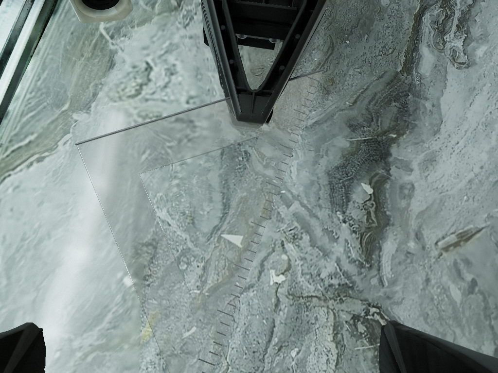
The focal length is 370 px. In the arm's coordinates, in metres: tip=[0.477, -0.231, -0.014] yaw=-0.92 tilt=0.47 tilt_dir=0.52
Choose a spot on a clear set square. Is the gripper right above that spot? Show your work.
Clear set square: pixel (149, 148)
Where the gripper would land: (214, 326)
Gap right in the image: about -0.033 m
Gap up in the image: about 0.078 m
Image right, in the arm's axes = (cos(yaw), sin(yaw)) = (cos(-0.92), sin(-0.92)) = (0.606, -0.796)
Image up, in the arm's axes = (-sin(yaw), cos(yaw)) = (0.796, 0.606)
Move = gap right * image right + gap up * image up = -0.033 * (0.606, -0.796) + 0.078 * (0.796, 0.606) = (0.042, 0.074) m
New position = tip + move = (0.477, -0.231) + (0.042, 0.074) = (0.519, -0.157) m
Distance to move = sqrt(0.042^2 + 0.074^2) = 0.085 m
Lined up (within 0.02 m)? 0.085 >= 0.02, so no
